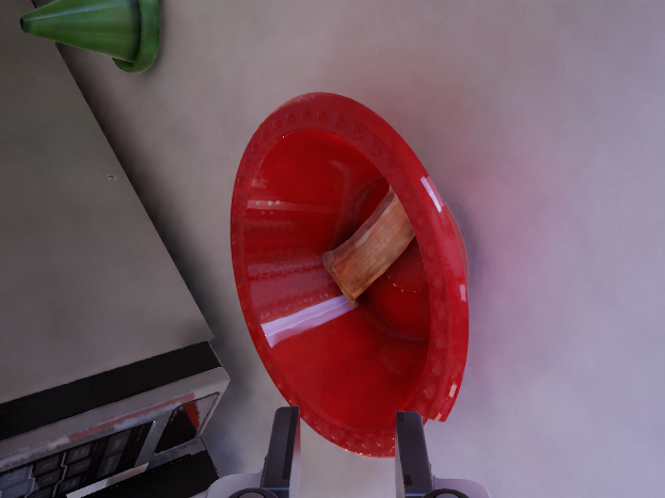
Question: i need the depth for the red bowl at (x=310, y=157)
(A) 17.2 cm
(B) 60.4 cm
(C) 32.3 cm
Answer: C

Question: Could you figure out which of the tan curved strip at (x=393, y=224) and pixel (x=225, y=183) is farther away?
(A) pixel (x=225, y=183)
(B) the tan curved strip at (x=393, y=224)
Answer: A

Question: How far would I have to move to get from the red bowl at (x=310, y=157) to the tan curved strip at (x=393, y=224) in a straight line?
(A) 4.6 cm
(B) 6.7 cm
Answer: A

